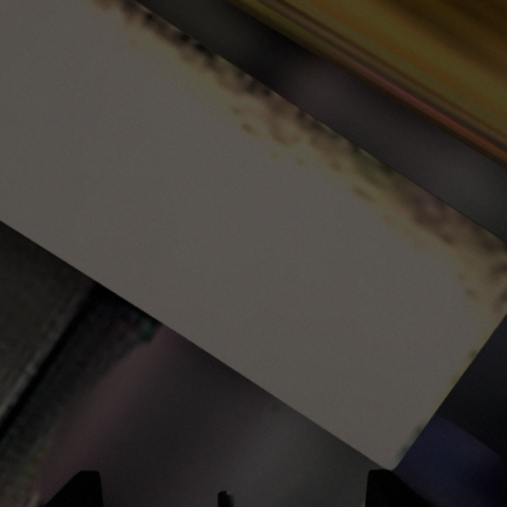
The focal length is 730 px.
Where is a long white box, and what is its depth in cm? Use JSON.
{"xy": [347, 341], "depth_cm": 14.4}
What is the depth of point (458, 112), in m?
0.144
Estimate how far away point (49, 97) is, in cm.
14.1
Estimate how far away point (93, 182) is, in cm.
14.2
